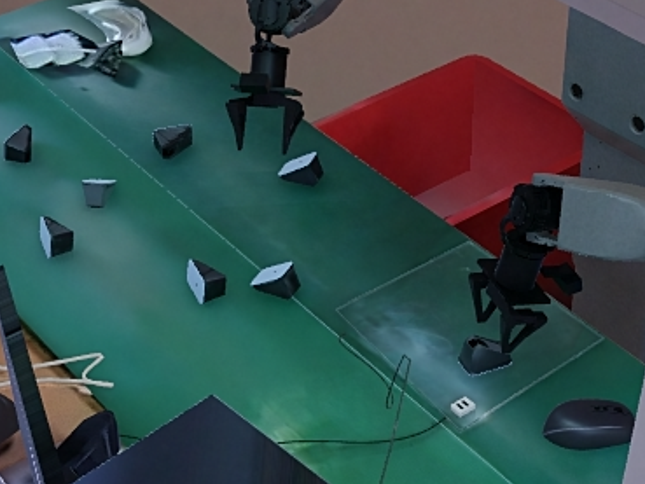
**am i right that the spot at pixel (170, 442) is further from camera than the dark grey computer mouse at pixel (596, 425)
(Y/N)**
N.

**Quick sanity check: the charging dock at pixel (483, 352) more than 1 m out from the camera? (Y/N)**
Y.

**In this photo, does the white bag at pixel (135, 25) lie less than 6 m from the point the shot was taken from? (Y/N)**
Y.

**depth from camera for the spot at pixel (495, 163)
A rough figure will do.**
Approximately 3.2 m.

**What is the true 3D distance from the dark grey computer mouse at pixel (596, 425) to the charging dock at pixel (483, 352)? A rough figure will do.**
~0.2 m

